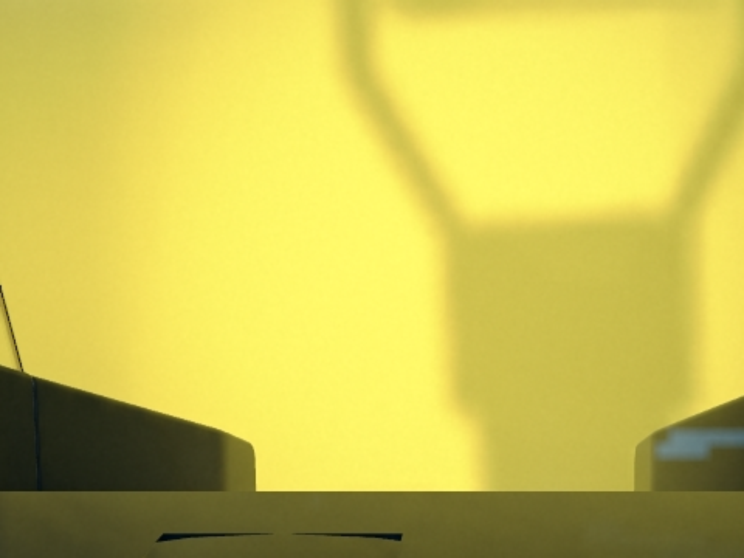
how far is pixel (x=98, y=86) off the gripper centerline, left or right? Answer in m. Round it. left by 0.09 m
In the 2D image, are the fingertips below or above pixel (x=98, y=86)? below
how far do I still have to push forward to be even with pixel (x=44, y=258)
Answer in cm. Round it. 15 cm
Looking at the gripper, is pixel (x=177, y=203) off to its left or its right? left
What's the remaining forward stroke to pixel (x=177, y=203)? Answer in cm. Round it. 14 cm
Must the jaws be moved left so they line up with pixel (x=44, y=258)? yep
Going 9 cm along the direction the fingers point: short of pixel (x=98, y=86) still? yep
